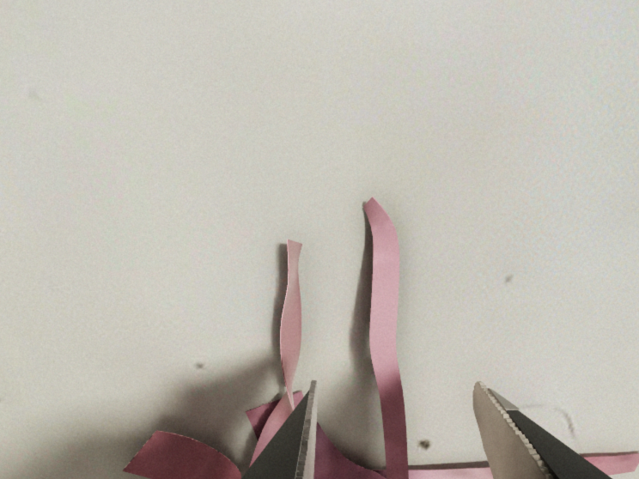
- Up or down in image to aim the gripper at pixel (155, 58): up
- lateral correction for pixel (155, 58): left
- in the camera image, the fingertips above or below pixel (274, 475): above
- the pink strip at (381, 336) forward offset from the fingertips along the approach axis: 2.3 cm
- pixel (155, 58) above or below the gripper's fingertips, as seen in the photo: above
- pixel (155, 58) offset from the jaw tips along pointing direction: 2.9 cm
